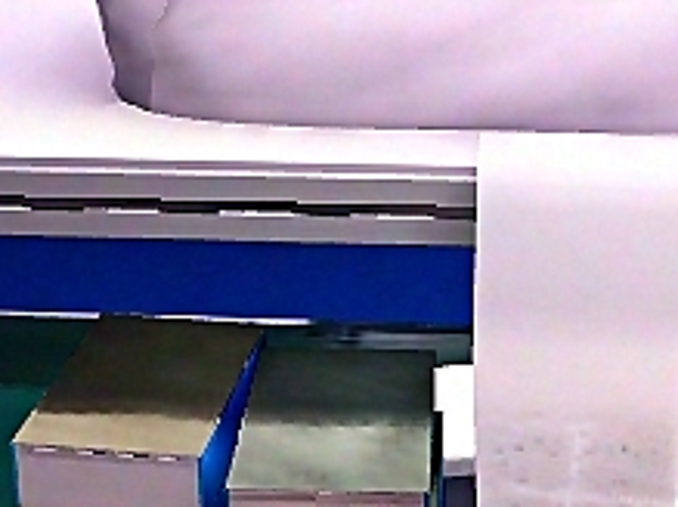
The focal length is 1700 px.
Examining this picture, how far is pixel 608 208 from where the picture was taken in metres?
0.855

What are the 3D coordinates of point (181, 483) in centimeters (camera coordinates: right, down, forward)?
(-8.8, 12.9, 95.3)

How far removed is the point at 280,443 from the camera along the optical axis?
96.2 cm

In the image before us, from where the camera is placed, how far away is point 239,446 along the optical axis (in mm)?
959

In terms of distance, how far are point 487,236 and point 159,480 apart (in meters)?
0.241

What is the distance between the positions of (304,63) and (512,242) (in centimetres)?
14.9

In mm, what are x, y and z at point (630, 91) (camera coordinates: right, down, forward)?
(152, -85, 891)

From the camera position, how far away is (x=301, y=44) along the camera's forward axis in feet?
2.968

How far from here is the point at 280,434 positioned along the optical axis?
3.187 ft

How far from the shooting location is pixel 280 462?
94.3 centimetres

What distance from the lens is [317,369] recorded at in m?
1.044

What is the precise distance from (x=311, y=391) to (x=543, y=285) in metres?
0.208

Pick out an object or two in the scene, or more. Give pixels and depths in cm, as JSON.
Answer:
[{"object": "stacked box", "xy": [320, 462], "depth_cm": 94.2}]

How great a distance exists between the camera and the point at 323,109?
2.999 feet
